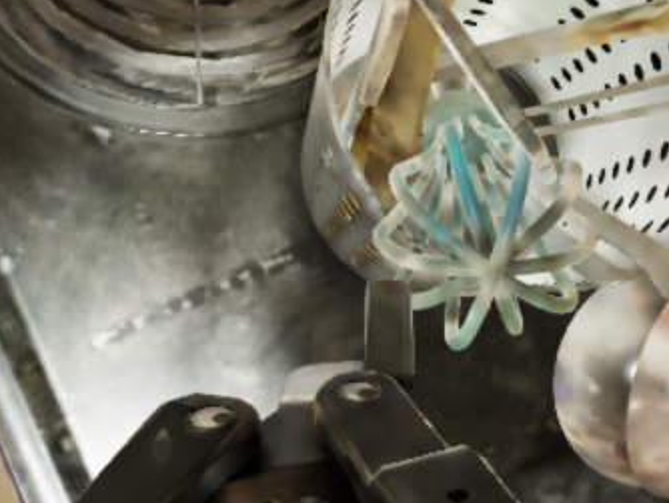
Prompt: Checking: how far is the whisk at <473, 149> from my camera right now (centimeters)?
Response: 29.3 cm

Prompt: Can you tell me which is farther away, the grey utensil at <503, 107> or the point at <31, 355>?
Response: the point at <31, 355>

Prompt: Where along the depth axis is the point at <205, 29>, counting from the camera (centimeters)?
Response: 45.8 cm

Prompt: is the point at <499, 43> nearer to camera compared to the point at <217, 229>
Response: yes

Prompt: What's the distance to the point at <19, 427> from the camera position (centimeters)?
Response: 40.0 cm

Prompt: What's the distance to the point at <85, 121> from the camera position (centimeters)?
Response: 42.0 cm

